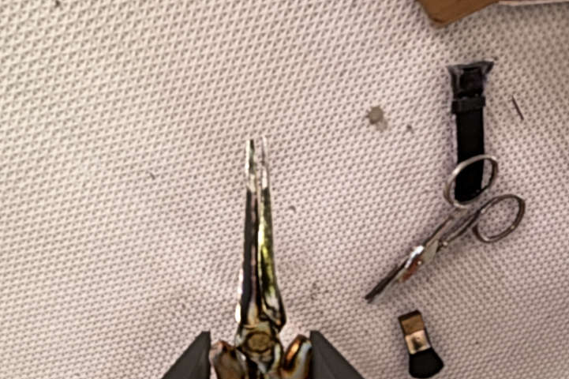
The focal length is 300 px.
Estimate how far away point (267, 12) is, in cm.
12.1
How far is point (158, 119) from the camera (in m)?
0.128
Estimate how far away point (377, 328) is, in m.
0.159
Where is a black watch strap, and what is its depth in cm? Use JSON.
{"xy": [467, 144], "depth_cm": 13.3}
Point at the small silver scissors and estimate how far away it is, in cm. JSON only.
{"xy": [428, 249], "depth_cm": 14.4}
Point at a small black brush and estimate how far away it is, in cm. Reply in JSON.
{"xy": [427, 356], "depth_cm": 15.8}
